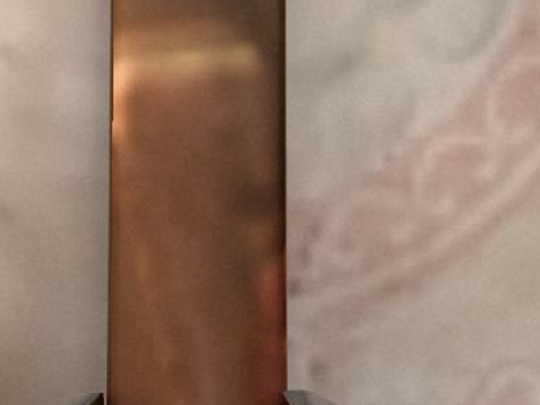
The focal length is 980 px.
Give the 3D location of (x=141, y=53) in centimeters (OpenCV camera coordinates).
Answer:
(-2.6, -3.0, 19.5)

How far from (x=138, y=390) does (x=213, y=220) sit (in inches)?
1.44

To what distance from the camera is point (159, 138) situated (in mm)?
194

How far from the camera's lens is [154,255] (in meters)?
0.191

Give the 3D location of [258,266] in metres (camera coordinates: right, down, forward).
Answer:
(-0.002, 0.013, 0.193)

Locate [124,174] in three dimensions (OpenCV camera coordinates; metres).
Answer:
(-0.029, -0.005, 0.192)

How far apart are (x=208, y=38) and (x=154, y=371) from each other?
67 millimetres

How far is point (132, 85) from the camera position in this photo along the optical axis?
0.636 ft

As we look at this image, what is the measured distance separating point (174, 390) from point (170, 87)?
6.0 centimetres

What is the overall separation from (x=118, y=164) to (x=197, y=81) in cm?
2.3

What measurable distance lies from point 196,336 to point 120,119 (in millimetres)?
46

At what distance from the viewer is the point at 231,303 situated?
192mm

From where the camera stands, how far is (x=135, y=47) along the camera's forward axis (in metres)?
0.195

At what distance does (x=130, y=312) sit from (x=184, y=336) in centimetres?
1.2

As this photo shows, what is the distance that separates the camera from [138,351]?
19.0cm

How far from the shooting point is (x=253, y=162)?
0.195m

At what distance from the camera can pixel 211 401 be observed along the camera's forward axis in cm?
19.0

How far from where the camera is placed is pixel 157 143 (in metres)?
0.193
